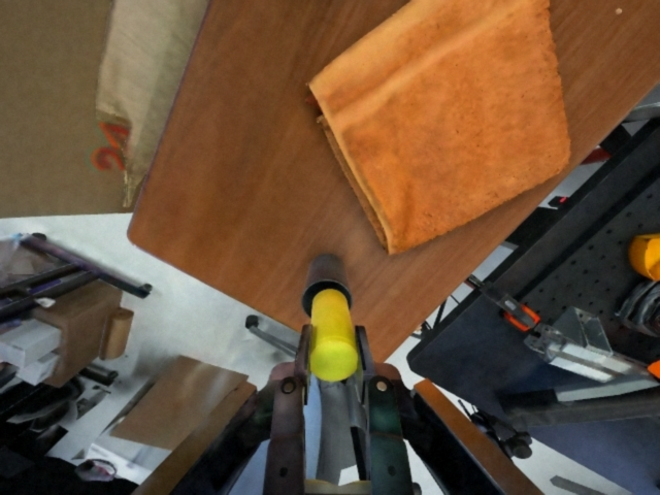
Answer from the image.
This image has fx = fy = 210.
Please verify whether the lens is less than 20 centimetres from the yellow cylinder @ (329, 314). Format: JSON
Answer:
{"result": true}
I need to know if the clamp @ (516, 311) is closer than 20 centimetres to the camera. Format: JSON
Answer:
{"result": false}
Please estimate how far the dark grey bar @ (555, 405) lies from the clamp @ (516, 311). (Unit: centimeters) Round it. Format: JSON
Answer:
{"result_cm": 20}
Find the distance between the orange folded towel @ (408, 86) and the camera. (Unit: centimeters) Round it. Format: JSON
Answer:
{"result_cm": 15}
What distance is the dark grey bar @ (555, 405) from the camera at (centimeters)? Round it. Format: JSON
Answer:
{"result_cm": 31}
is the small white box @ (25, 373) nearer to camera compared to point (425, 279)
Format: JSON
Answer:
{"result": false}
